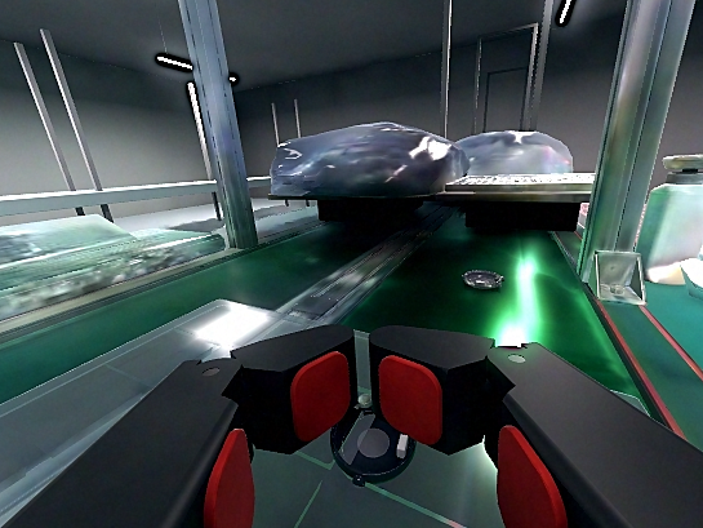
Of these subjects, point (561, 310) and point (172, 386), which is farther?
point (561, 310)

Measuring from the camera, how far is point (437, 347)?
122 mm

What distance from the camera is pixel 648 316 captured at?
24.7cm

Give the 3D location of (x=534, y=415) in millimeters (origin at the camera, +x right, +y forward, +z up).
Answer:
(51, 77, -42)

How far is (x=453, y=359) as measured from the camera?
0.112m

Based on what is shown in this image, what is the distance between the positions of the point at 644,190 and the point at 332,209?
2.043 ft

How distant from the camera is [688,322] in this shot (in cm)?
24.8

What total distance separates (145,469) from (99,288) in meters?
0.449

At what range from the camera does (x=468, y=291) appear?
1.140 feet

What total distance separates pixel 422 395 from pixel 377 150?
418 mm

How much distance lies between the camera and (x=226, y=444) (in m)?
0.082

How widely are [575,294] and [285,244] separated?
1.670ft

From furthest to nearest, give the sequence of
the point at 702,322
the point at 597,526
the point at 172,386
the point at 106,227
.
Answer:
the point at 106,227
the point at 702,322
the point at 172,386
the point at 597,526

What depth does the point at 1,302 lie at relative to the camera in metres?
0.340

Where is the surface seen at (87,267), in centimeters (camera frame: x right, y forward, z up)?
(-34.8, 40.9, -0.5)

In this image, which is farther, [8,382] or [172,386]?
[8,382]

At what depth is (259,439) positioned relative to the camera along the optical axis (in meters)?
0.125
